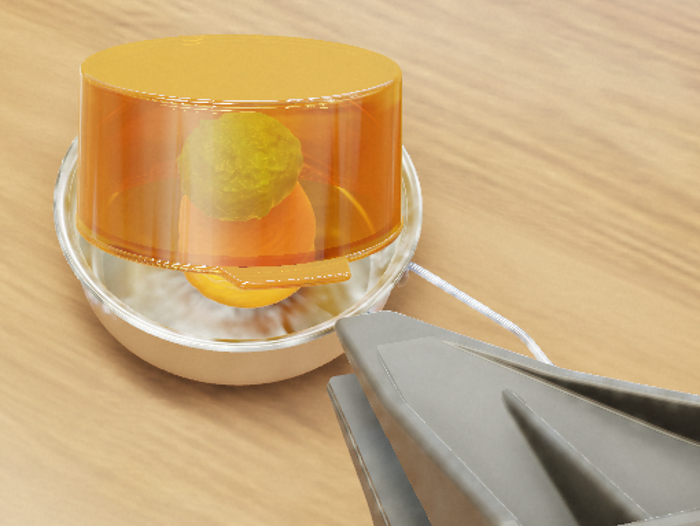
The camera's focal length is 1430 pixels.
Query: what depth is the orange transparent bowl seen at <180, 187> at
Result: 32 centimetres
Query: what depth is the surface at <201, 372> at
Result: 36 centimetres
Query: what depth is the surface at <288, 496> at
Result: 35 centimetres
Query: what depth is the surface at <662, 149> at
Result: 43 centimetres
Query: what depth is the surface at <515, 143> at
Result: 43 centimetres
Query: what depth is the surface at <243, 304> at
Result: 38 centimetres
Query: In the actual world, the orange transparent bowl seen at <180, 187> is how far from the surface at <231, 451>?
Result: 7 centimetres
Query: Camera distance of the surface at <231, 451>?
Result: 36 centimetres
